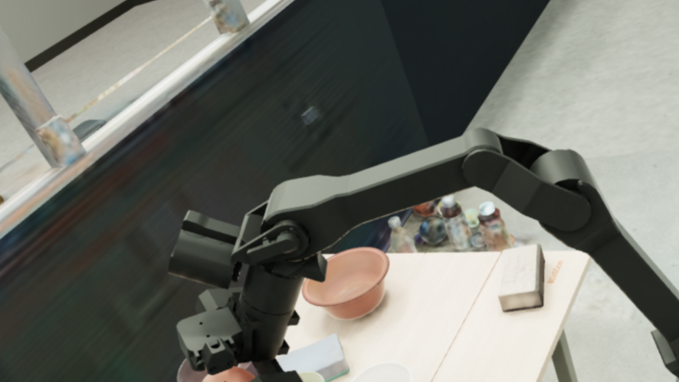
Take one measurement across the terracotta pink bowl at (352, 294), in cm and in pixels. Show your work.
Actual size ≈ 14.5 cm
Edges: (323, 309), (384, 252)
Size in pixels = √((384 - 323)² + (309 - 252)²) = 83 px
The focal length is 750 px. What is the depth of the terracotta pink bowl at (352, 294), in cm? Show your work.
Depth = focal length · actual size / size in pixels = 750 · 14.5 / 83 = 131.0 cm
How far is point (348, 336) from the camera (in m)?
1.234
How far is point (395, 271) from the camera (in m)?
1.337
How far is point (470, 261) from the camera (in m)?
1.282
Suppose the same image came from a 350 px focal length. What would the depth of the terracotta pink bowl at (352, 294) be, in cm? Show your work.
Depth = focal length · actual size / size in pixels = 350 · 14.5 / 83 = 61.1 cm
